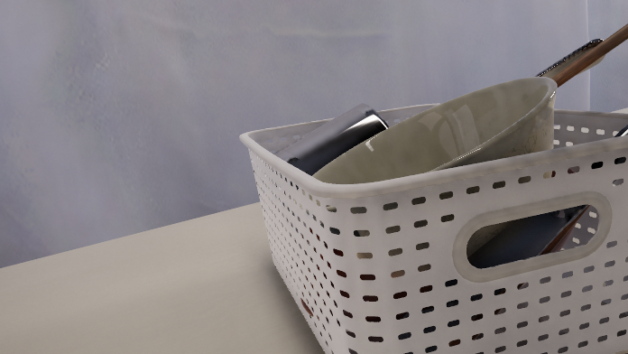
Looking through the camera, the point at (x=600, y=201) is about 18.2cm away.
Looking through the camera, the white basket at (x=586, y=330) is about 19.7cm away.
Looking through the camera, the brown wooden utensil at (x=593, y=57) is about 26.9cm away.
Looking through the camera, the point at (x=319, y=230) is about 18.4cm away.
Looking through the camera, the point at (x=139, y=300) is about 32.4cm away.
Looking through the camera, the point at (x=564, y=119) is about 25.8cm away.
